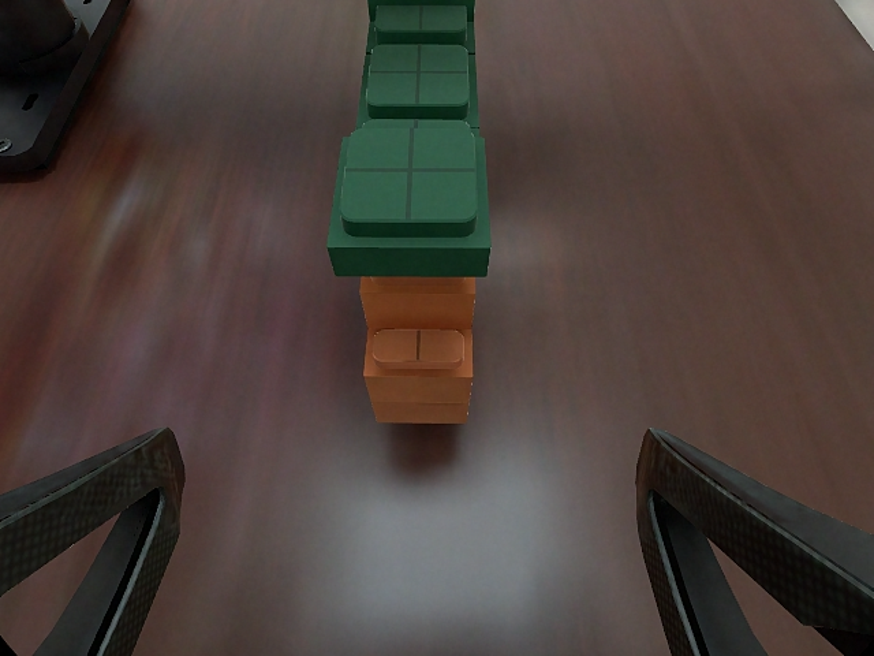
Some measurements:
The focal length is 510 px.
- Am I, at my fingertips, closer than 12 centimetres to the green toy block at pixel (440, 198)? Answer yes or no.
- Yes.
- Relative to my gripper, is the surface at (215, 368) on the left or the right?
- Left.
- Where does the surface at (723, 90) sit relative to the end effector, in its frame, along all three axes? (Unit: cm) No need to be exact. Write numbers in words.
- Right: nineteen centimetres, up: five centimetres, forward: twenty-seven centimetres.
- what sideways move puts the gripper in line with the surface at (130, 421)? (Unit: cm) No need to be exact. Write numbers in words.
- Left: twelve centimetres.
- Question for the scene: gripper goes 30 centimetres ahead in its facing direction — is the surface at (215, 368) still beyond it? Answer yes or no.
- No.
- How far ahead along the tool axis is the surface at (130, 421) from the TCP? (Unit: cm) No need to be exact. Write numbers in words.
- Eight centimetres.
